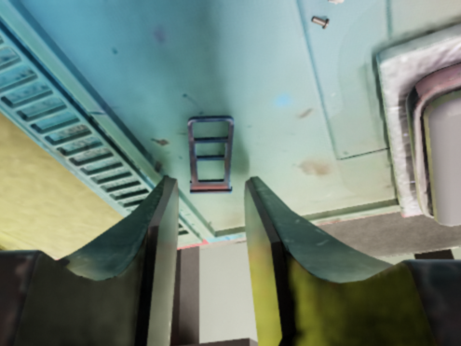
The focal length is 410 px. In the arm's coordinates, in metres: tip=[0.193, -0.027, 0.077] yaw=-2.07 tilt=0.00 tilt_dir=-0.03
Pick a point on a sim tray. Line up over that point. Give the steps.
Sim tray: at (212, 186)
Spot straight below the gripper: (209, 159)
Offset right in the image ≈ 0.001 m
Offset up in the image ≈ -0.015 m
Image right, in the arm's axes = (cos(yaw), sin(yaw)) = (cos(-2.07), sin(-2.07)) = (-0.479, -0.878)
Image up, in the arm's axes = (-sin(yaw), cos(yaw)) = (0.878, -0.479)
Move = offset right × image right + offset up × image up = 0.001 × (-0.479, -0.878) + (-0.015) × (0.878, -0.479) = (-0.014, 0.006) m
Goal = tip + move = (0.193, -0.027) + (-0.014, 0.006) = (0.179, -0.021) m
Length of the move = √((-0.014)² + 0.006²) = 0.015 m
Lined up to begin with (within 0.02 m)? 0.015 < 0.02, so yes
